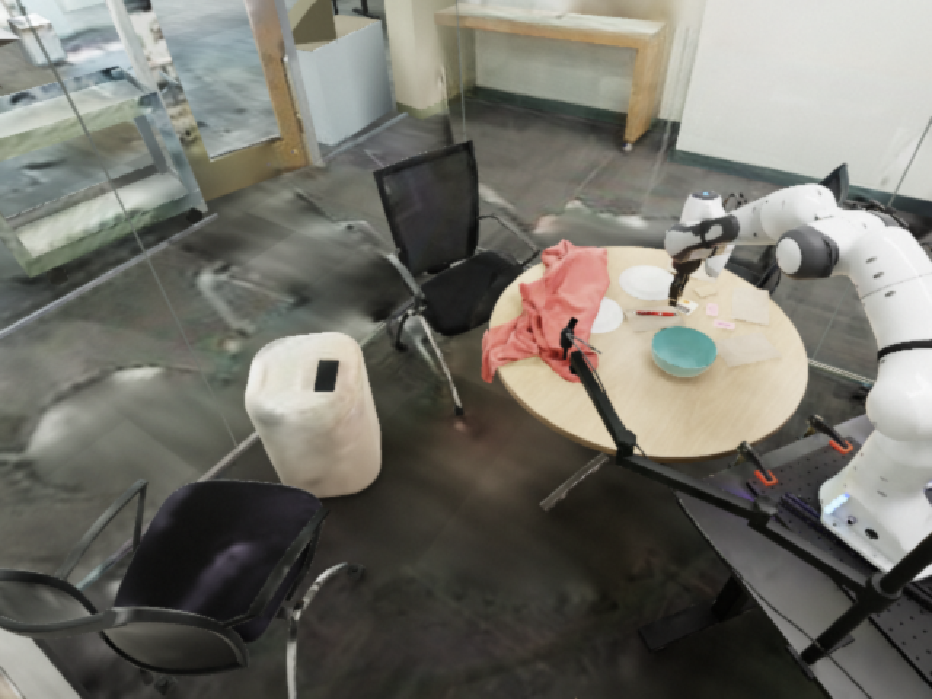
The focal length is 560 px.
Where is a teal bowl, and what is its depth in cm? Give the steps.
Pixel: (669, 353)
Endpoints: (651, 351), (717, 351)
Size in pixels = 717 - 651 = 66 px
Physical size ~ 18.6 cm
Distance = focal length * physical size / size in pixels = 560 * 18.6 / 66 = 157.8 cm
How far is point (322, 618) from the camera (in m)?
1.819
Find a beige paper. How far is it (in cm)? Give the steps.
Pixel: (638, 322)
Endpoints: (627, 320), (679, 316)
Size in pixels = sqrt((679 - 627)**2 + (320 - 316)**2) = 52 px
Physical size ~ 16.5 cm
Distance = focal length * physical size / size in pixels = 560 * 16.5 / 52 = 177.7 cm
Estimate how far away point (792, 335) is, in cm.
164.2
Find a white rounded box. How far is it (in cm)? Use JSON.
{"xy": [334, 414], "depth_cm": 181.9}
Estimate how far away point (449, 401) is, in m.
2.470
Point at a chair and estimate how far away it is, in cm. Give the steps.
Pixel: (204, 590)
Endpoints: (180, 676), (184, 486)
Size in pixels = sqrt((184 - 180)**2 + (676 - 486)**2) = 190 px
Physical size ~ 50.0 cm
Distance = focal length * physical size / size in pixels = 560 * 50.0 / 190 = 147.4 cm
